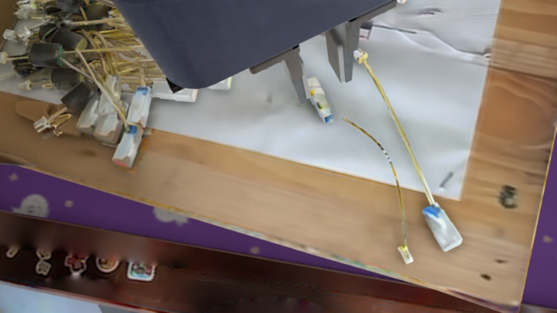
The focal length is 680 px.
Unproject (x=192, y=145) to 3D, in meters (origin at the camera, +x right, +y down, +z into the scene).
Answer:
(-0.057, -0.007, 0.448)

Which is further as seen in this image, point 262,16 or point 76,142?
point 76,142

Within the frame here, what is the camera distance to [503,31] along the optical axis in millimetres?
447

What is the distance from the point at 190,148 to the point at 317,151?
0.084 metres

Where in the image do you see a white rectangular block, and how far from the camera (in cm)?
[443,224], 39.5 cm

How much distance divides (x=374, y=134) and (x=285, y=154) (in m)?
0.058

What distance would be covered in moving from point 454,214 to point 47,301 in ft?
1.913

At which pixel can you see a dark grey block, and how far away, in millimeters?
(38, 57), 467 millimeters

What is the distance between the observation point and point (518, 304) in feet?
1.252

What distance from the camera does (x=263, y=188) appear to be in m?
0.430

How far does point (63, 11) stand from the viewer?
47.9 centimetres

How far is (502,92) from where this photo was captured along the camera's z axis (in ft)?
1.413

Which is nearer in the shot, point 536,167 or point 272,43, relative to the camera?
point 272,43

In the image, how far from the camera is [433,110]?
17.01 inches

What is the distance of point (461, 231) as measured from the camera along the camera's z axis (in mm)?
401

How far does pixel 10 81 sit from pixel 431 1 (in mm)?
302

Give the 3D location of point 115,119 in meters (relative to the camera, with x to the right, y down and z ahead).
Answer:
(-0.109, -0.025, 0.452)

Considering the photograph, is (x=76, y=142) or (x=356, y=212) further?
(x=76, y=142)

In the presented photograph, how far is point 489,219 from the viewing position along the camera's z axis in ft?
1.317
